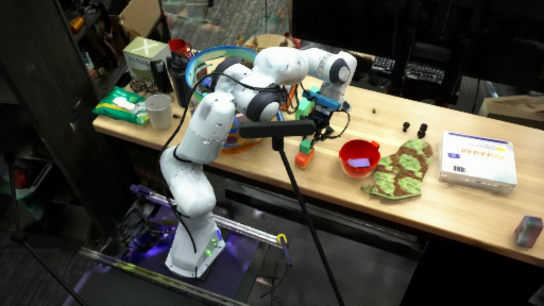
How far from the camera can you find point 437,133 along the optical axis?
1.714m

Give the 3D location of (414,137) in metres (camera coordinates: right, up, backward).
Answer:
(0.555, 0.060, -1.702)

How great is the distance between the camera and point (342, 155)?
160.0 cm

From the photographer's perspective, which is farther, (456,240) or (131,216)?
(131,216)

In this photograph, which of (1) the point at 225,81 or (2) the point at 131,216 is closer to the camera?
(1) the point at 225,81

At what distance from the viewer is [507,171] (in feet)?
4.932

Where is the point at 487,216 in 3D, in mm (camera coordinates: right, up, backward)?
(717, -211, -1461)

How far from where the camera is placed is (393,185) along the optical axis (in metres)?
1.521

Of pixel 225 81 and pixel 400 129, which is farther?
pixel 400 129

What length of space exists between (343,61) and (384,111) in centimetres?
44.4

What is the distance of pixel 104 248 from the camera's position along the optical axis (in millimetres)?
1561

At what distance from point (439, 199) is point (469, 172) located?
0.136m

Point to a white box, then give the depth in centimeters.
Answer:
(489, 155), 155.2 centimeters

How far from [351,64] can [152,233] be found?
910 mm

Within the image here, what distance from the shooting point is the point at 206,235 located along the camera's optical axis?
144.8 centimetres

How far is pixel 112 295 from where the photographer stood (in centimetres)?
144.5

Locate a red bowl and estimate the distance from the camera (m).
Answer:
(371, 150), 1.595 m

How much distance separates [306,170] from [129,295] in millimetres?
740

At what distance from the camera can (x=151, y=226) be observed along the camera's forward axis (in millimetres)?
1559

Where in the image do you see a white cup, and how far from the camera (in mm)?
[157, 112], 1665 mm
